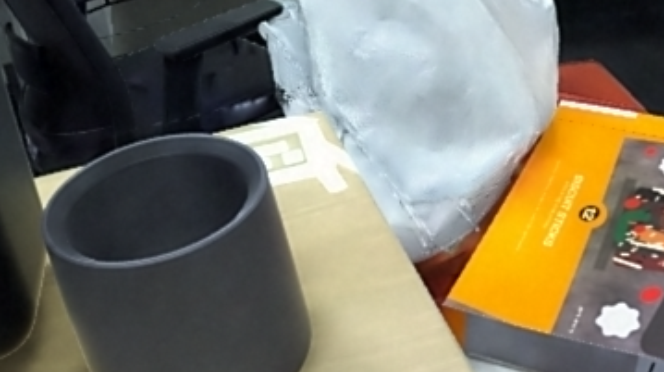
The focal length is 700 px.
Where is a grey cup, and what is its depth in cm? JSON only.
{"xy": [158, 260], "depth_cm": 21.2}
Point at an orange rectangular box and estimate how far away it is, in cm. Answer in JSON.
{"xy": [613, 239], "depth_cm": 53.0}
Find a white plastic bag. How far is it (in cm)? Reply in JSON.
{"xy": [437, 60], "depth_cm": 57.4}
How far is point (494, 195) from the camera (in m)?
0.643
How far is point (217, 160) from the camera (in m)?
0.275
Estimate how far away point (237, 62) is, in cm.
143.3
